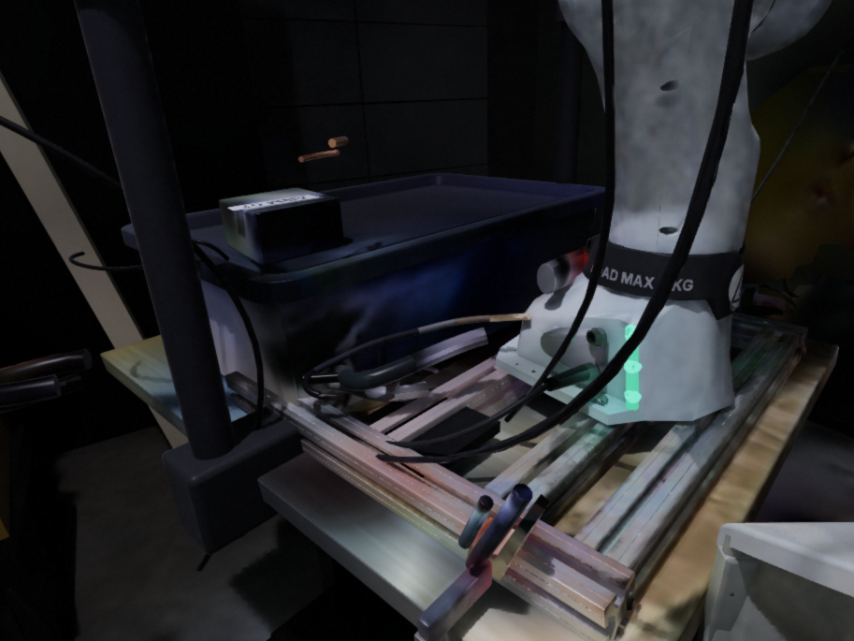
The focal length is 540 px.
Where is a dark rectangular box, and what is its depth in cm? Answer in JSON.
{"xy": [264, 241], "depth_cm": 52.5}
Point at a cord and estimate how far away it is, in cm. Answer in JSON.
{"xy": [441, 326], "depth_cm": 54.7}
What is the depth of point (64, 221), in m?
1.141
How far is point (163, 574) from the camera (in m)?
1.356
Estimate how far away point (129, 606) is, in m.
1.270
